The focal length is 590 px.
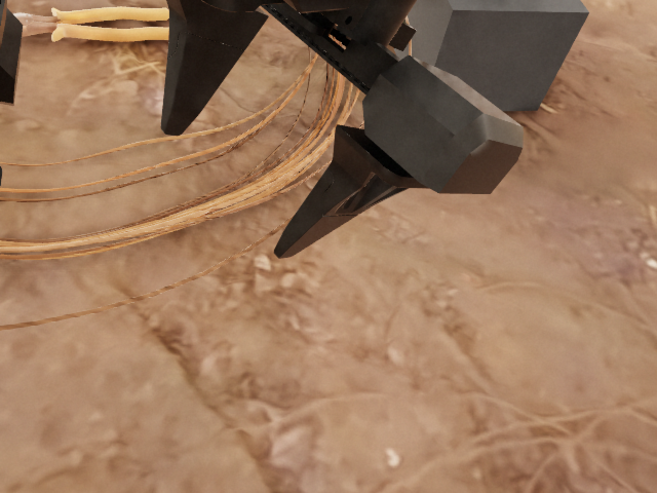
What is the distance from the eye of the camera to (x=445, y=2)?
1.787 ft

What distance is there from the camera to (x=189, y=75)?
27.4cm

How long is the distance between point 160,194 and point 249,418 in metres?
0.217

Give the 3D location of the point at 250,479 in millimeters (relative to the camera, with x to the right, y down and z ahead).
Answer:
(-49, 146, 369)

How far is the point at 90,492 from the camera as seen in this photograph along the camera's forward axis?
1.176ft

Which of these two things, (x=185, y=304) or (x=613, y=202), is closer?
(x=185, y=304)

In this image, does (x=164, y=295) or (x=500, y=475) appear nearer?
(x=500, y=475)

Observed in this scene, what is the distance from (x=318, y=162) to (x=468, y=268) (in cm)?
17.5

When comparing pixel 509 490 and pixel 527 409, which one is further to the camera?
pixel 527 409

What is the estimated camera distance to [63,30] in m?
0.603

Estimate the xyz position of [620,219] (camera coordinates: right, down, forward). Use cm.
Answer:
(29.0, -2.7, 58.4)

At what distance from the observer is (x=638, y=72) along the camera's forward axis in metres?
0.729

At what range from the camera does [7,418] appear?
1.261ft

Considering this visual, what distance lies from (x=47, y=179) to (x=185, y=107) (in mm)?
284

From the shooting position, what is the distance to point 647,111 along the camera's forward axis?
0.681 meters

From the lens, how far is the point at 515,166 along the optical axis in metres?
0.619

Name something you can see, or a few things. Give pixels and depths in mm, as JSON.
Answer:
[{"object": "yellow handled pliers", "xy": [54, 25], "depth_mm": 606}]

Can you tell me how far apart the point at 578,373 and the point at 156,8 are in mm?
564
